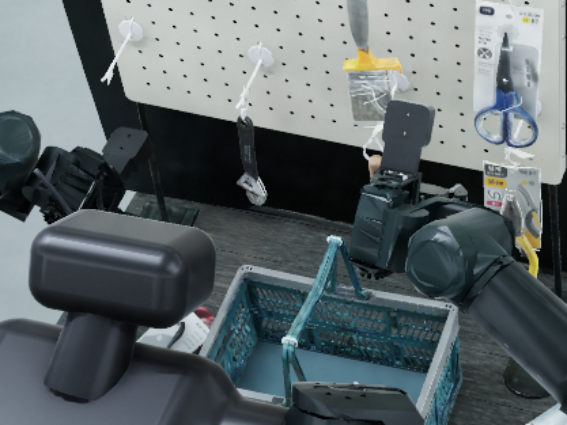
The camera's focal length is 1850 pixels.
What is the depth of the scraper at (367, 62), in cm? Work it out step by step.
True size ~ 6.4 cm
Opposite edges: (344, 62), (399, 62)
Apparent size = 399 - 344 = 55 px
Distance = focal length * true size / apparent size = 1850 * 6.4 / 55 = 215.3 cm
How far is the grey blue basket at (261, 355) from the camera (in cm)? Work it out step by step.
True size ~ 31.1 cm
Opposite edges: (219, 308), (457, 342)
Apparent size = sqrt((457 - 219)**2 + (342 - 308)**2) = 240 px
Distance = focal length * true size / apparent size = 1850 * 31.1 / 240 = 239.7 cm
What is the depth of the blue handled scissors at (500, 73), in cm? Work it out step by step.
True size ~ 7.5 cm
Opposite edges: (474, 72), (539, 75)
Apparent size = sqrt((539 - 474)**2 + (75 - 72)**2) = 65 px
Distance = focal length * true size / apparent size = 1850 * 7.5 / 65 = 213.5 cm
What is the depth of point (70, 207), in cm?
217.6
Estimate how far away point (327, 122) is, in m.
2.38
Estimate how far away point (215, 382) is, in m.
1.66
